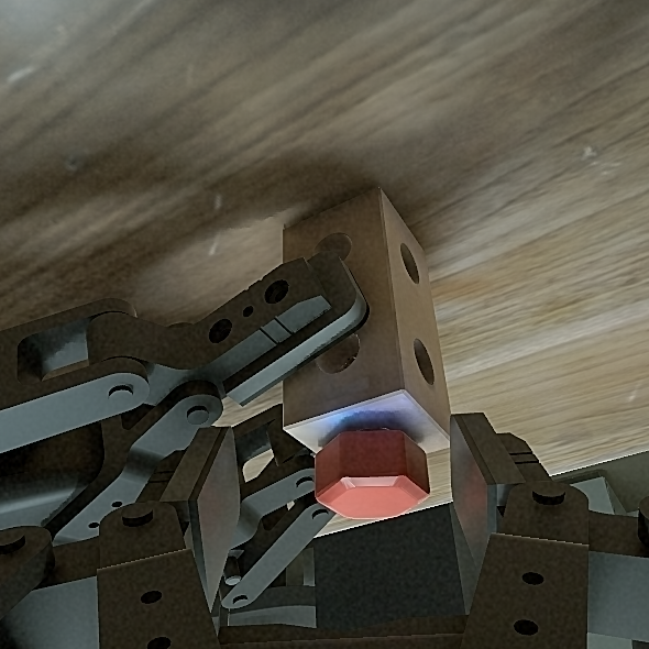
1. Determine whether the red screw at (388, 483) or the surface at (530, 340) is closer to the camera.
The red screw at (388, 483).
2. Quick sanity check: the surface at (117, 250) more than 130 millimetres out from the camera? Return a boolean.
True
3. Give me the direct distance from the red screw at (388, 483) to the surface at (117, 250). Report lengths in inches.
Approx. 4.0 inches.
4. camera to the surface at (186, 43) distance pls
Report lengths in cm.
Approx. 14.7 centimetres.
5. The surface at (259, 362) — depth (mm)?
Approx. 158 millimetres.
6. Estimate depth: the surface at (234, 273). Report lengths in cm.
Approx. 20.4 centimetres.
